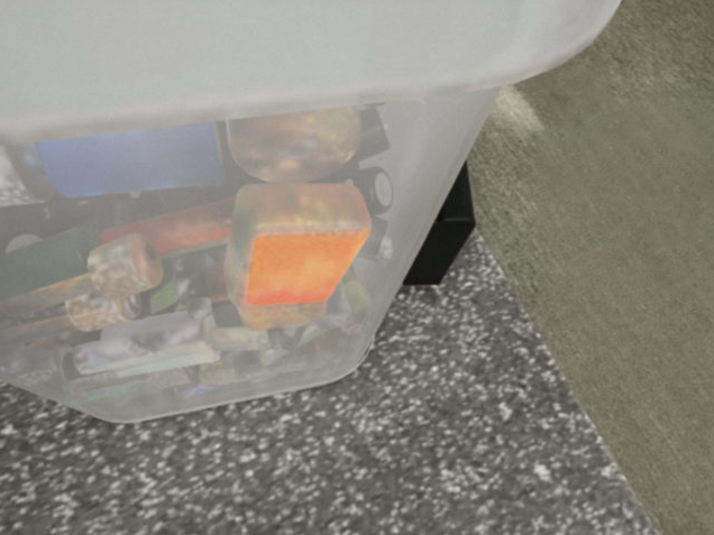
The surface at (475, 449) has a depth from the camera of 240 mm.
The depth at the surface at (89, 501) is 217 mm.
The nearer to the camera, of the surface at (357, 408) and the surface at (635, 402), is the surface at (357, 408).
Relative to the camera, the surface at (661, 304) sits at a depth of 1283 mm.
